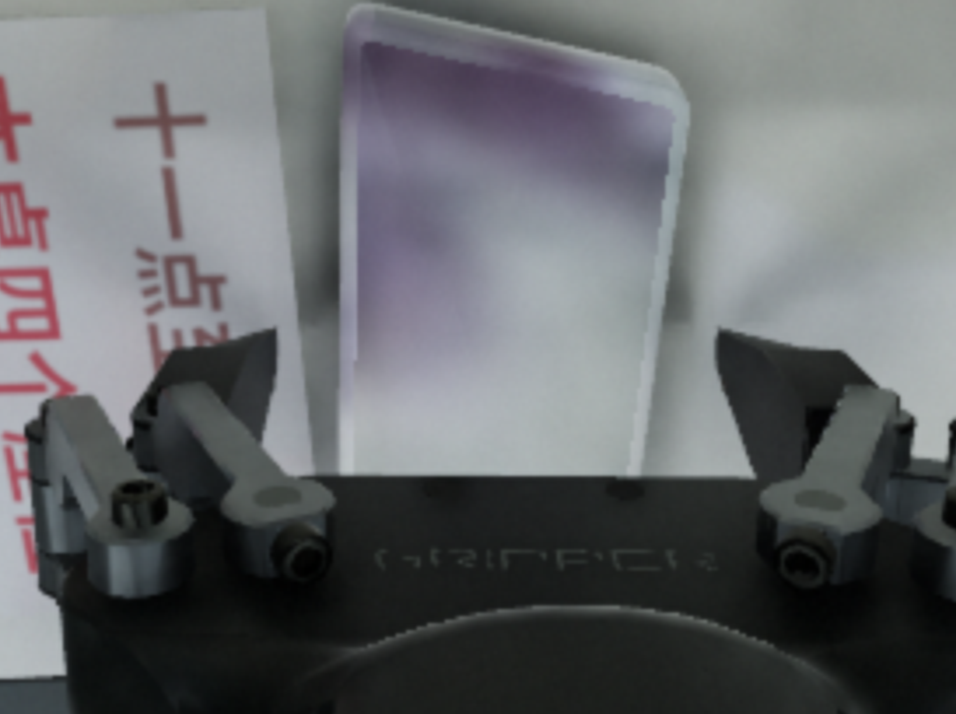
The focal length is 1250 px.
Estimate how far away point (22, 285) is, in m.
0.23
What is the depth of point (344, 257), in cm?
21.2
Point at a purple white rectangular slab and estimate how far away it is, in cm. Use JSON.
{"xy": [492, 369], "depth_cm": 21.9}
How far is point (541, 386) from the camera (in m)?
0.22
